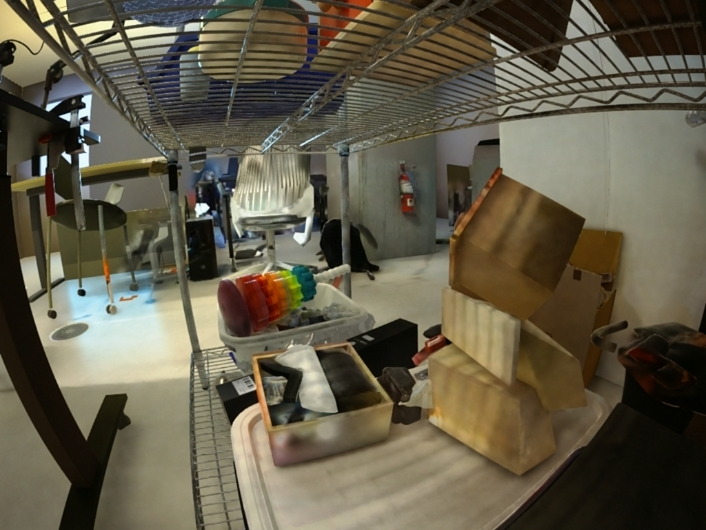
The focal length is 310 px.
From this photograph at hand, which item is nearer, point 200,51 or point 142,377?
point 200,51

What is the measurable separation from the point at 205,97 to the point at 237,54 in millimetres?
143

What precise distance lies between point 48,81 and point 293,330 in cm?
91.6

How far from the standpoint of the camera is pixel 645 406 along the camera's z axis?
0.256m

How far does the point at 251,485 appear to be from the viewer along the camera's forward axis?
0.238 metres

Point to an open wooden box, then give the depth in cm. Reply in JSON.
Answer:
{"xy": [309, 428], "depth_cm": 27.4}

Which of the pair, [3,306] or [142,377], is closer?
[3,306]

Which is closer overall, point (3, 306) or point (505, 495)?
point (505, 495)

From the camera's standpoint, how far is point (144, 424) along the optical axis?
0.654m

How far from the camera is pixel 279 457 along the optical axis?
27.3cm

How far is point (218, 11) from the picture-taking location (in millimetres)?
215

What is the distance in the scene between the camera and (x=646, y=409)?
0.834 feet

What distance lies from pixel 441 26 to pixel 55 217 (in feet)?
6.957

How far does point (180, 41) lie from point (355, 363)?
21.35 inches

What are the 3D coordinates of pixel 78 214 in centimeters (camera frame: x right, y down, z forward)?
(-50.2, -9.1, 41.3)

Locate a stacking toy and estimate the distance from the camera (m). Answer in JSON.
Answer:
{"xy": [236, 316], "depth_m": 0.656}

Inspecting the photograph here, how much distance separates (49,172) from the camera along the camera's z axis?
1.216ft

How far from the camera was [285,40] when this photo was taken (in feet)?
0.798

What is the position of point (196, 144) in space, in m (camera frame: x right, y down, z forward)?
(-0.389, -0.298, 0.672)
